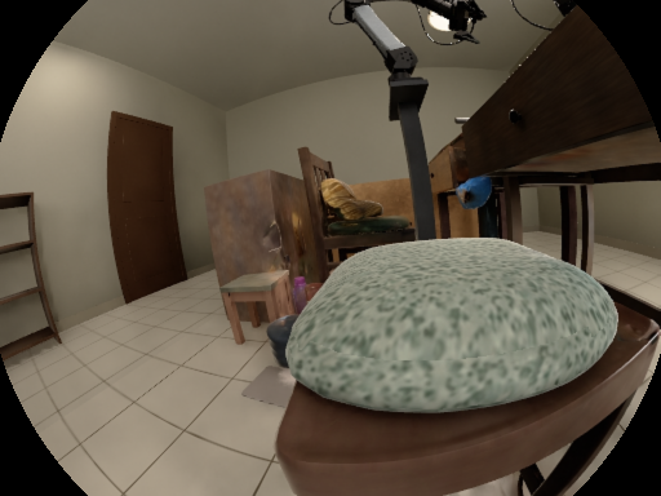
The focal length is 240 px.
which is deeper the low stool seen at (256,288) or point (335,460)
The low stool seen at (256,288) is more distant.
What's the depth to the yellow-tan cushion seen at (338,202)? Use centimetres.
The depth is 115.2 centimetres.
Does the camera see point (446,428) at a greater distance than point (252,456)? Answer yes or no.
No.
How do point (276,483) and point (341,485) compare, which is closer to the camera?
Pretty sure it's point (341,485).
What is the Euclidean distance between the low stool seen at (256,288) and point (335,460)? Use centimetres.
Somewhere around 95.0 centimetres.
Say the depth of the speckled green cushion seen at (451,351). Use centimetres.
Somewhere near 9.6 centimetres.
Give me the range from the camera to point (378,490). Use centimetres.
6.8 centimetres.
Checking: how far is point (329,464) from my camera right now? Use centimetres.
7.1 centimetres.
